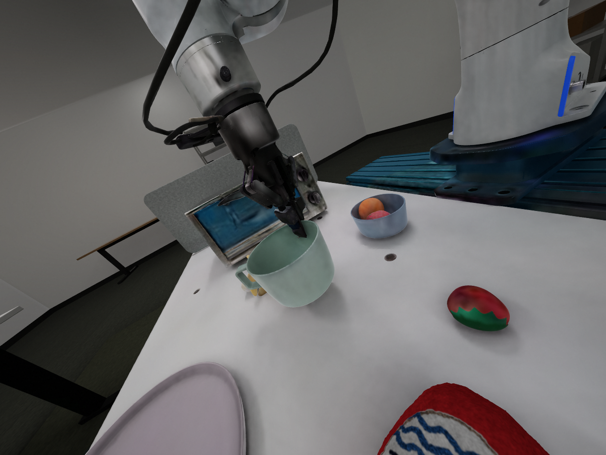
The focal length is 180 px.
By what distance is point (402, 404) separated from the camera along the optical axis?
0.553ft

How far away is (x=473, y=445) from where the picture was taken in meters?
0.092

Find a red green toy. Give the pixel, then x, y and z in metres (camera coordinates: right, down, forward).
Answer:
[485, 306], at (0.177, 0.077, 0.172)

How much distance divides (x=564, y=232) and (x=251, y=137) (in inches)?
16.81

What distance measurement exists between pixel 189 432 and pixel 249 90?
437 millimetres

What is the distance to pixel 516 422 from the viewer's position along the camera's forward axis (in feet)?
0.346

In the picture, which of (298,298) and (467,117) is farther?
(467,117)

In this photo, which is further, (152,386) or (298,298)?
(152,386)

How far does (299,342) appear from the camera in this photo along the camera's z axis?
0.262 m

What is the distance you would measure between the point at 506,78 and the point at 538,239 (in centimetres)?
24.7

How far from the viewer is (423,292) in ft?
0.808

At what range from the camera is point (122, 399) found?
1.031 feet

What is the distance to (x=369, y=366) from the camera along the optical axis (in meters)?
0.204

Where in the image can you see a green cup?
(303, 273)

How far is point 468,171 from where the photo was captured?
1.248 ft

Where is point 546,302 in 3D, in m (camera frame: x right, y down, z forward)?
(0.253, 0.078, 0.185)

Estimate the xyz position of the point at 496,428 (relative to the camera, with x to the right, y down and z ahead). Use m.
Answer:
(0.105, 0.109, 0.096)

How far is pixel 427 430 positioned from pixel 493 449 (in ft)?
0.093

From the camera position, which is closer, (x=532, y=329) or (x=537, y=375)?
(x=537, y=375)
